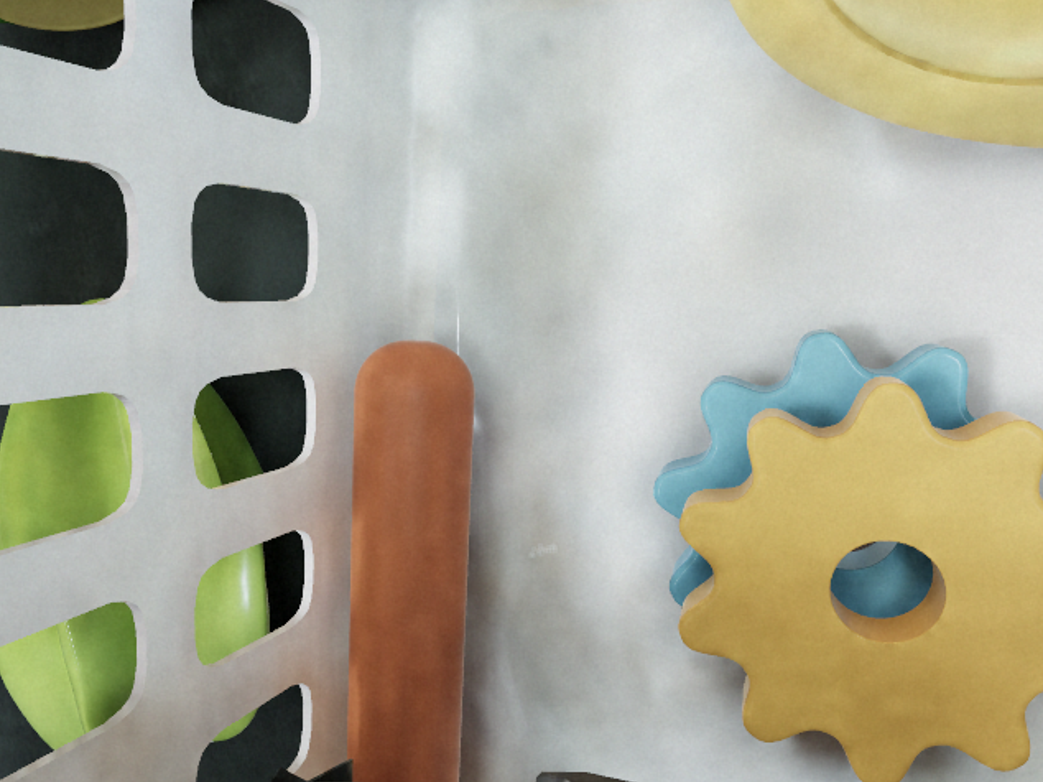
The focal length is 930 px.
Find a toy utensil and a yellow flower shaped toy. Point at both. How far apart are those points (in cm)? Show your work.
Toy utensil: at (428, 502), depth: about 14.0 cm
Yellow flower shaped toy: at (815, 669), depth: about 12.2 cm
Offset in the image plane: about 5.5 cm
Depth offset = 14.0 - 12.2 = 1.8 cm
Total distance = sqrt(offset in the image plane^2 + depth offset^2) = sqrt(5.5^2 + 1.8^2) = 5.8 cm
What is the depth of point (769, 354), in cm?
13.7
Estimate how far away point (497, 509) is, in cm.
15.5
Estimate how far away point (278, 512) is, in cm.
13.8
